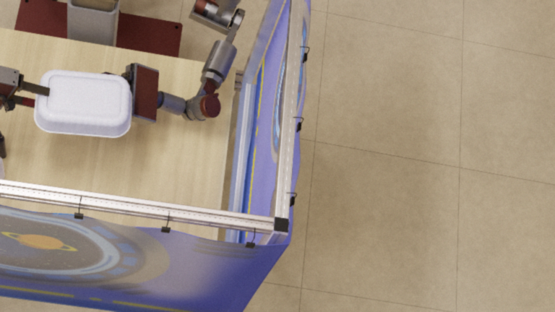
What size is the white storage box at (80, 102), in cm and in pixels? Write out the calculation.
Real span ~ 23.9 cm
Opposite edges: (35, 99), (132, 107)
Apparent span = sqrt((132 - 35)**2 + (107 - 99)**2) = 97 px
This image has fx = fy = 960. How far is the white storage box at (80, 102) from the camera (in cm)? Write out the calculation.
Distance = focal length * real span / apparent span = 960 * 23.9 / 97 = 236.5 cm
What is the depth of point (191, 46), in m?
3.816
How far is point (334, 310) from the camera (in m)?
3.507
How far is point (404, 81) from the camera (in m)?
3.953
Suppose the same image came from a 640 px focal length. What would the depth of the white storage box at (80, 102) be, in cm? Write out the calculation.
Distance = focal length * real span / apparent span = 640 * 23.9 / 97 = 157.7 cm
